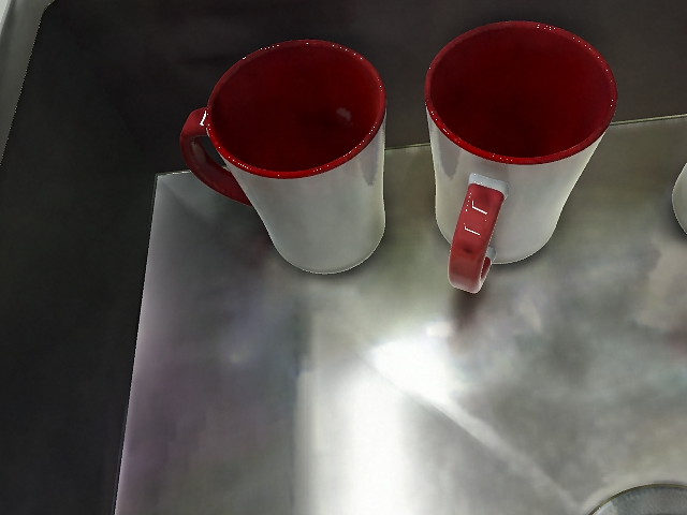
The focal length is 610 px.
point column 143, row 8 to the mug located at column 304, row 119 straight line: 10.3 cm.
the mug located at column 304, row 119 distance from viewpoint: 35.9 cm.
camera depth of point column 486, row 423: 33.2 cm.
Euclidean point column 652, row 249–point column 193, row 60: 28.9 cm.
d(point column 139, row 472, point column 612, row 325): 27.6 cm.
